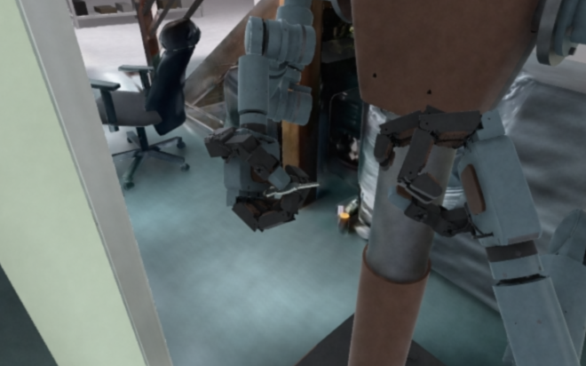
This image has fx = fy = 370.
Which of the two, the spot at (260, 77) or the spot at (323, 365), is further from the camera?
The spot at (323, 365).

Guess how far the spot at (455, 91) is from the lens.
0.504 meters.

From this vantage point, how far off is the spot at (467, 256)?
1.673 meters.

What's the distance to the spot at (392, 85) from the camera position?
0.574 meters.

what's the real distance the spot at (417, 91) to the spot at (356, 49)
0.137 meters.

